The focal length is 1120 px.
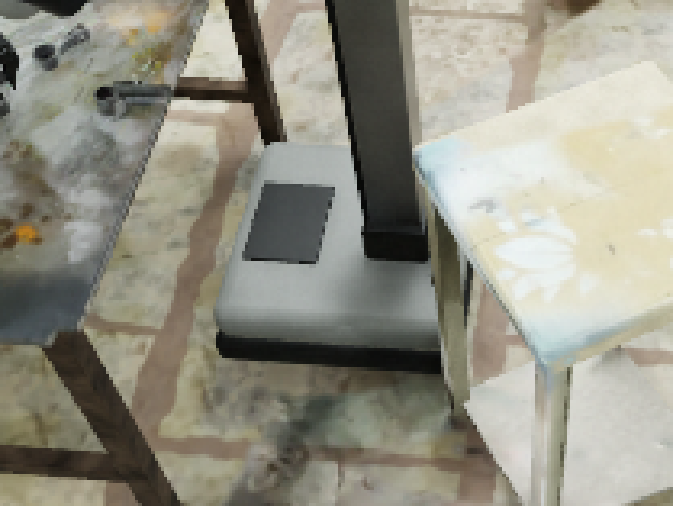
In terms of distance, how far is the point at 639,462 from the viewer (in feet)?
6.749

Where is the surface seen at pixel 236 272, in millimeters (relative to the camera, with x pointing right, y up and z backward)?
(-188, -37, -2243)

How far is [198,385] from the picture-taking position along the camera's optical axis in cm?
234.2

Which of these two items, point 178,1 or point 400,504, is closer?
point 178,1

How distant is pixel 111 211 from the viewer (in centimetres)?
161.6

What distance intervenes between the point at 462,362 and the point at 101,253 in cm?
76.4

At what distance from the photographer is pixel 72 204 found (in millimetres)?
1632

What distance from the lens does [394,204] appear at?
210.9 centimetres

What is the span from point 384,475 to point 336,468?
0.095 meters

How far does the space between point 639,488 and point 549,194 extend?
74.0 cm

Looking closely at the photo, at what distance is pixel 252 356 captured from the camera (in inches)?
89.03

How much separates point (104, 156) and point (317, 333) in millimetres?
641

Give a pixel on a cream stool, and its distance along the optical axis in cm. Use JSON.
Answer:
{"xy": [574, 433], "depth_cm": 211.2}

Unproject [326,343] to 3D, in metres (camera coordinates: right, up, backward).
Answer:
(-0.014, -0.175, -2.217)

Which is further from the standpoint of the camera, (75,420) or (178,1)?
(75,420)

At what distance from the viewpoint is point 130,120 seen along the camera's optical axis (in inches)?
67.67

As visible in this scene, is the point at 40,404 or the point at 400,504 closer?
the point at 400,504

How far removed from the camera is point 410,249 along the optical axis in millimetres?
2164
